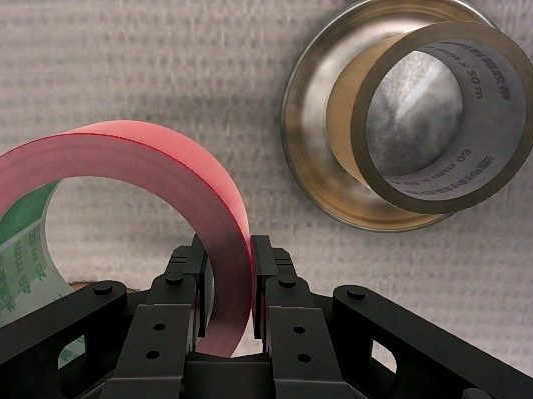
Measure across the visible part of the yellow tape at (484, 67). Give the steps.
Actual size ~ 9.1 cm
Edges: (407, 32), (466, 208)
Size in pixels = sqrt((466 - 407)**2 + (208 - 32)**2) = 186 px
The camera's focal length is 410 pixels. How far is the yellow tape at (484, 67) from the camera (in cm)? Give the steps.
Depth = focal length * actual size / size in pixels = 410 * 9.1 / 186 = 20.1 cm
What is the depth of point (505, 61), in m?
0.19
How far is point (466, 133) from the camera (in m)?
0.24
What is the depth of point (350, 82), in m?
0.21
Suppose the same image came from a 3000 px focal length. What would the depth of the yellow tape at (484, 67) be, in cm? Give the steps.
Depth = focal length * actual size / size in pixels = 3000 * 9.1 / 186 = 146.8 cm
